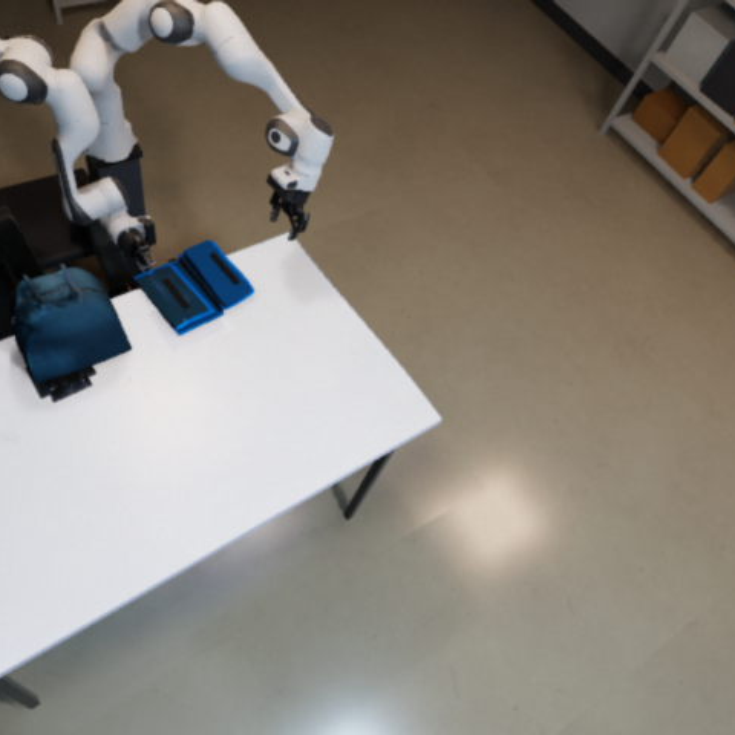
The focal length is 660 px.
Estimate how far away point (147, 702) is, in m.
2.03
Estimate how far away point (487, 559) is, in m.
2.46
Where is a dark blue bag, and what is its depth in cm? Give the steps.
Position in the image: (52, 334)
Edge pixels: (15, 338), (110, 300)
Size in the image = sqrt((110 - 15)**2 + (338 - 300)**2) = 102 px
Physical size ~ 24.2 cm
Distance = focal length * physical size / size in the image = 660 * 24.2 / 102 = 156.6 cm
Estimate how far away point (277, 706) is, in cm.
208.7
